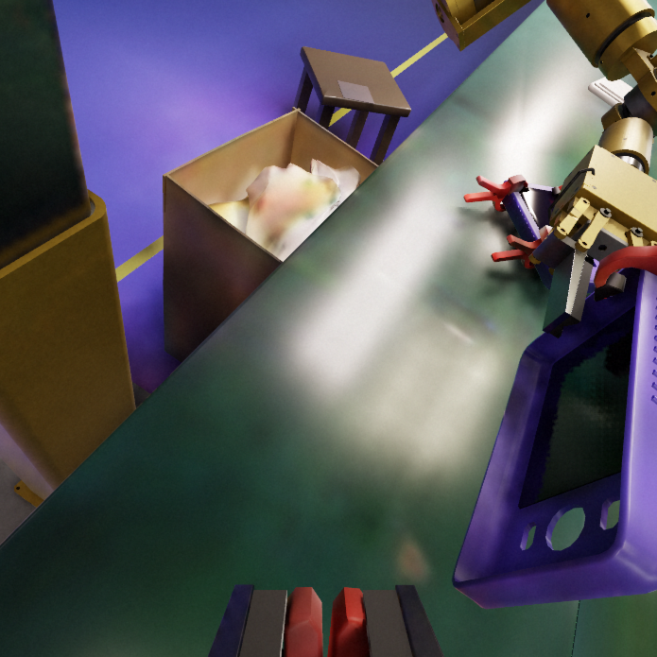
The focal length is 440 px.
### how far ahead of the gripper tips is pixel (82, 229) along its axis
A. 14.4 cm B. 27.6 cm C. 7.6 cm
B

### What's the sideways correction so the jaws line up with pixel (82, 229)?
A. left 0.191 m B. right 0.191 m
A

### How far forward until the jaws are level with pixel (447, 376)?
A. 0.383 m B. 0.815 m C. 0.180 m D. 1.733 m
A

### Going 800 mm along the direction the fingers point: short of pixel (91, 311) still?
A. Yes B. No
B

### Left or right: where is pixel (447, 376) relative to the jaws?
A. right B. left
A

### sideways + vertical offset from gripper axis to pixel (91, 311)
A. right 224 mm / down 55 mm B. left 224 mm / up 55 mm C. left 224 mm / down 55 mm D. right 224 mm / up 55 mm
B

